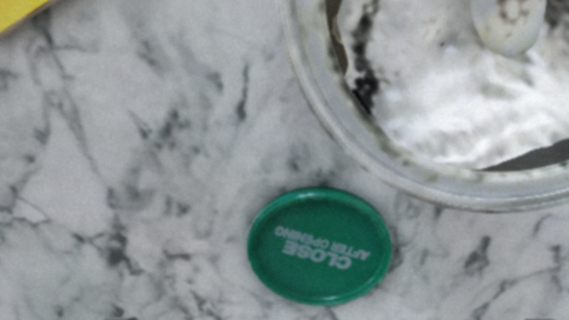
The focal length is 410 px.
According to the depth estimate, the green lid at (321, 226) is 9.2 inches from the camera.
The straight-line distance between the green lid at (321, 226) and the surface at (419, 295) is 3.5 inches.
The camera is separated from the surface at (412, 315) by 10.5 inches.
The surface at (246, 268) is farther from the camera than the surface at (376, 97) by 6.6 inches.
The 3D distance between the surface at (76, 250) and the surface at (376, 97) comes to 9.4 inches.
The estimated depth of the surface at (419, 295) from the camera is 10.1 inches.
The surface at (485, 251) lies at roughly 9.2 inches from the camera.
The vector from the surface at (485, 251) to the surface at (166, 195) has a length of 7.6 inches.
